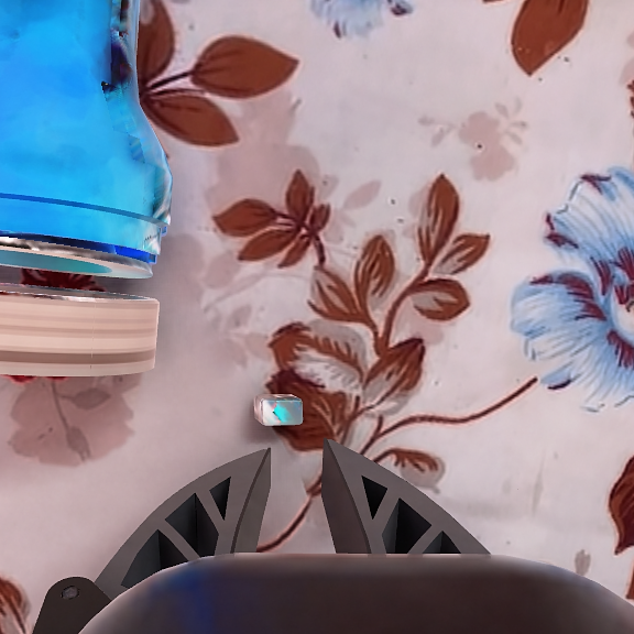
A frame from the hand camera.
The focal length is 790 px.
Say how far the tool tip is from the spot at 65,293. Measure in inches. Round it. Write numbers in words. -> three inches
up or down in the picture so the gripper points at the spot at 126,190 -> up
